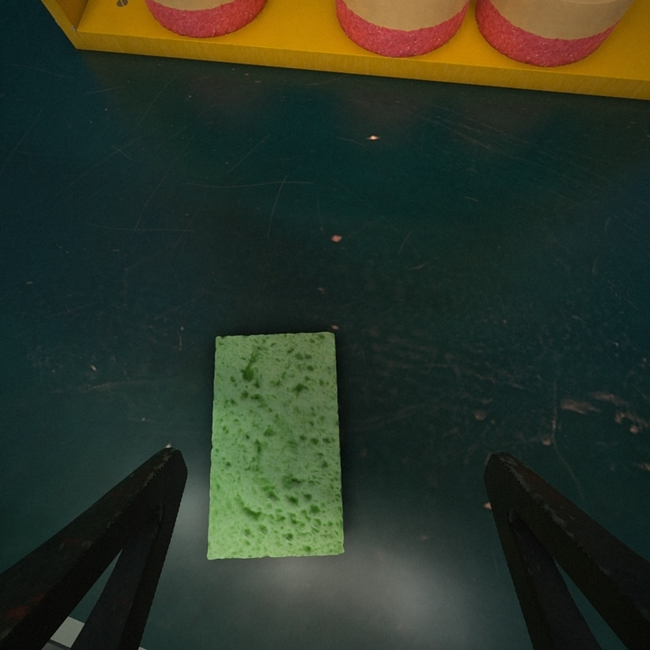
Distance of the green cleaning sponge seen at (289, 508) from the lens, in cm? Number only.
16.6
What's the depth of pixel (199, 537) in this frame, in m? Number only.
0.182
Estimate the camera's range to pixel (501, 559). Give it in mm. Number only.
176
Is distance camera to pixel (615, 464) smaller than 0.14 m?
no
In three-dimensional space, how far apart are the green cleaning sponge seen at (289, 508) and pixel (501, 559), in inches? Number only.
4.7
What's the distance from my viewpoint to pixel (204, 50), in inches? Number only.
9.9
